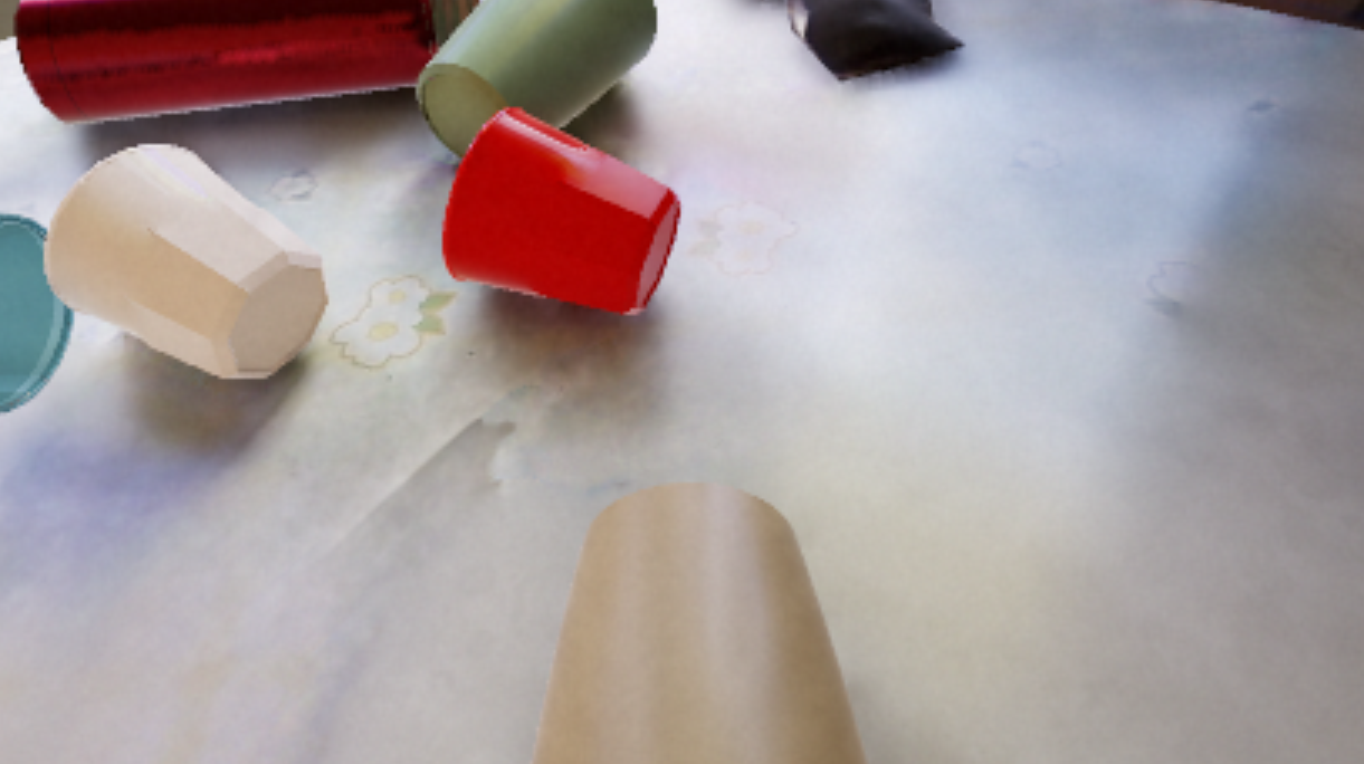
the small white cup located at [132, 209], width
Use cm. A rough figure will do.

6 cm.

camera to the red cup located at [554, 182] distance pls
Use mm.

287 mm.

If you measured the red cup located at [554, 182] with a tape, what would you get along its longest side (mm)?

81 mm.

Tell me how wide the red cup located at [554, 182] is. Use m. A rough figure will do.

0.05 m.

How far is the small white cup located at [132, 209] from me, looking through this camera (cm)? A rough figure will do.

28 cm.

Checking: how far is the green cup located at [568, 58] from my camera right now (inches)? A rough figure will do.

15 in.

